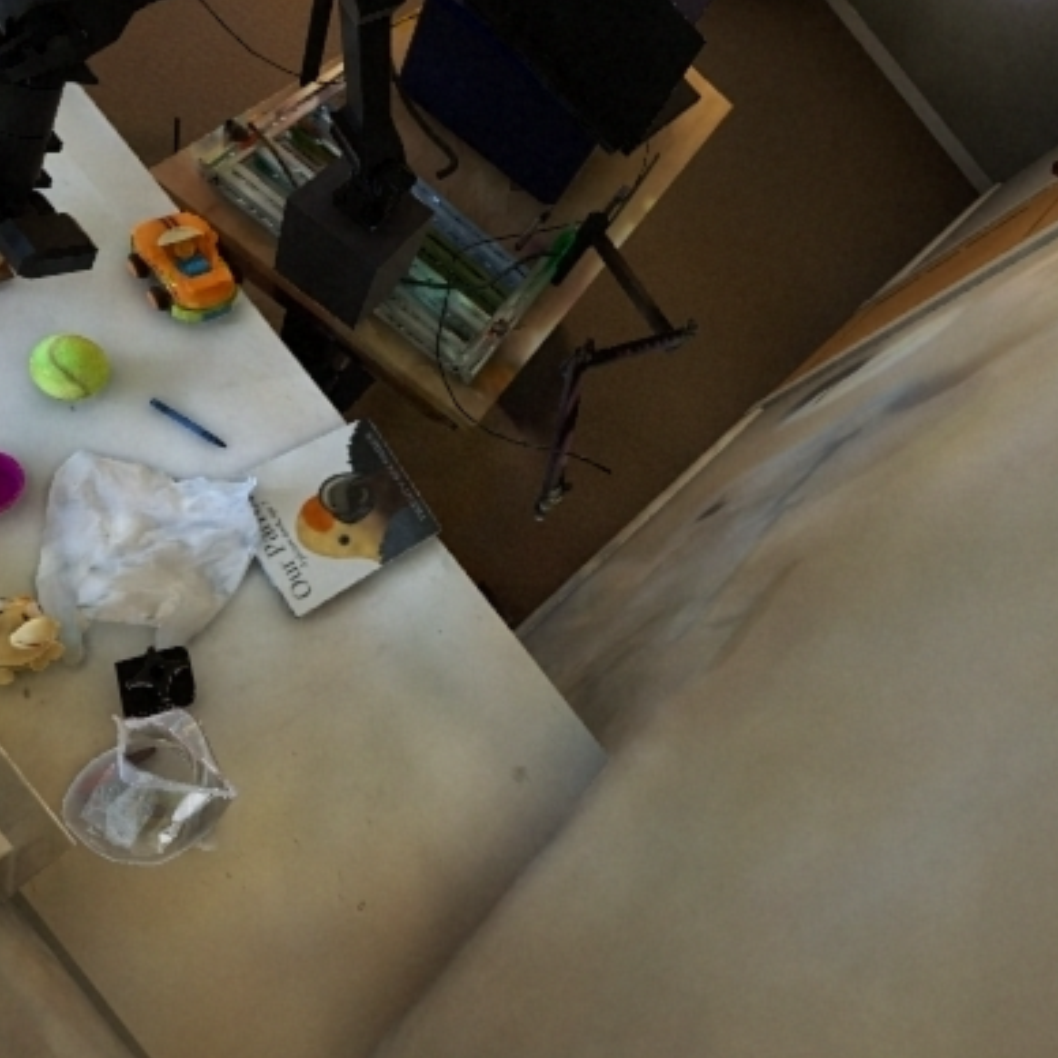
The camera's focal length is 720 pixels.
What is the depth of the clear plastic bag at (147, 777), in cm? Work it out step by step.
Actual size ~ 11.6 cm
Endpoints: (142, 717), (156, 864)
Apparent size = sqrt((156 - 142)**2 + (864 - 717)**2) = 148 px
Depth = focal length * actual size / apparent size = 720 * 11.6 / 148 = 56.4 cm
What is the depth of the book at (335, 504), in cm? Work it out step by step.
Actual size ~ 18.3 cm
Endpoints: (253, 555), (400, 465)
Apparent size = sqrt((400 - 253)**2 + (555 - 465)**2) = 172 px
Depth = focal length * actual size / apparent size = 720 * 18.3 / 172 = 76.6 cm
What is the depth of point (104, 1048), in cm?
53.0
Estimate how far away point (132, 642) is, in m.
0.67
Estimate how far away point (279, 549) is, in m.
0.74
